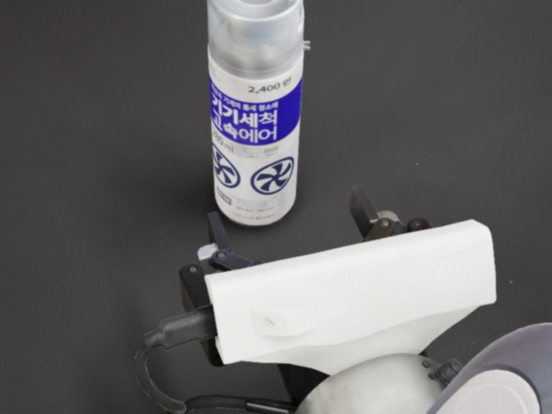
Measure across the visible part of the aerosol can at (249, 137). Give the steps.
Actual size: about 5.9 cm
Opposite edges: (212, 135), (298, 140)
Size in pixels = sqrt((298 - 212)^2 + (140 - 135)^2) = 86 px
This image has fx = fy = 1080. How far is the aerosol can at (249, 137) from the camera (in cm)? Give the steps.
Depth = focal length * actual size / size in pixels = 1080 * 5.9 / 86 = 74.1 cm
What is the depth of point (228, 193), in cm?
76.7
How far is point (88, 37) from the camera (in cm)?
90.2
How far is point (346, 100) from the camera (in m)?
0.866
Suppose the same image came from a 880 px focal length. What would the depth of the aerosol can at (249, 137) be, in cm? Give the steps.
Depth = focal length * actual size / size in pixels = 880 * 5.9 / 86 = 60.4 cm
